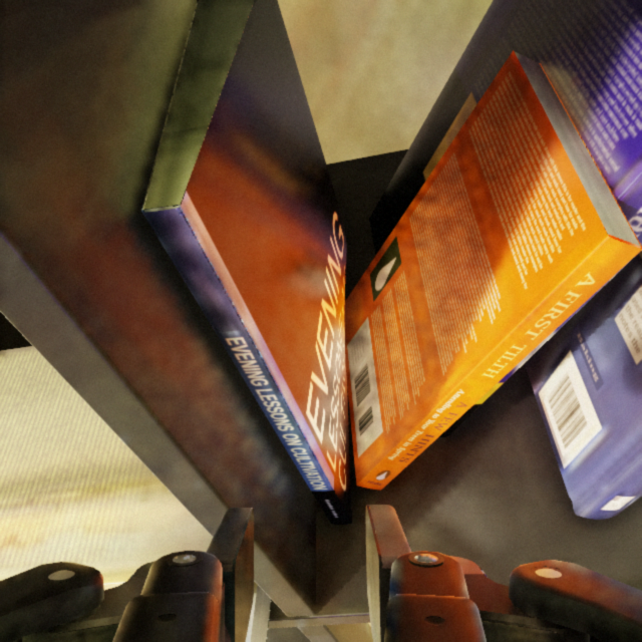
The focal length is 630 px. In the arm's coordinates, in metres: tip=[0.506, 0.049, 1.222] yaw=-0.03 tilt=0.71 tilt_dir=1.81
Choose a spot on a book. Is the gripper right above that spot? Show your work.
Book: pixel (225, 196)
Going straight down, the gripper lands: below the image
Offset right in the image ~ -0.026 m
Offset up in the image ~ 0.114 m
Image right, in the arm's axes = (cos(yaw), sin(yaw)) = (cos(-0.03), sin(-0.03)) = (1.000, -0.030)
Image up, in the arm's axes = (-sin(yaw), cos(yaw)) = (0.030, 1.000)
Move = offset right * image right + offset up * image up = -0.026 * (1.000, -0.030) + 0.114 * (0.030, 1.000) = (-0.023, 0.115) m
Goal = tip + move = (0.506, 0.049) + (-0.023, 0.115) = (0.483, 0.164) m
Length of the move = sqrt((-0.023)**2 + 0.115**2) = 0.117 m
Lined up (within 0.02 m)? 0.117 >= 0.02, so no
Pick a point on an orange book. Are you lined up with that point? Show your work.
Orange book: pixel (464, 294)
Going straight down, the gripper lands: below the image
Offset right in the image ~ 0.053 m
Offset up in the image ~ 0.146 m
Image right, in the arm's axes = (cos(yaw), sin(yaw)) = (cos(-0.03), sin(-0.03)) = (1.000, -0.030)
Image up, in the arm's axes = (-sin(yaw), cos(yaw)) = (0.030, 1.000)
Move = offset right * image right + offset up * image up = 0.053 * (1.000, -0.030) + 0.146 * (0.030, 1.000) = (0.057, 0.144) m
Goal = tip + move = (0.506, 0.049) + (0.057, 0.144) = (0.563, 0.193) m
Length of the move = sqrt(0.057**2 + 0.144**2) = 0.155 m
Lined up (within 0.02 m)? 0.155 >= 0.02, so no
